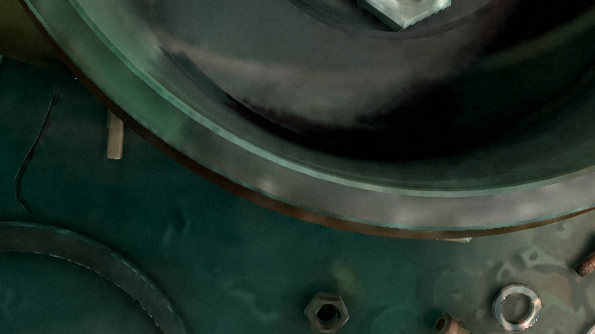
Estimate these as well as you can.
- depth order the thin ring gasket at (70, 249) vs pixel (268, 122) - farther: thin ring gasket at (70, 249)
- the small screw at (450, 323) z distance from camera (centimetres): 13
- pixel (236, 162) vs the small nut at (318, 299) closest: pixel (236, 162)
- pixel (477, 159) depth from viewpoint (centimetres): 8
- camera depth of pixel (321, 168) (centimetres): 7
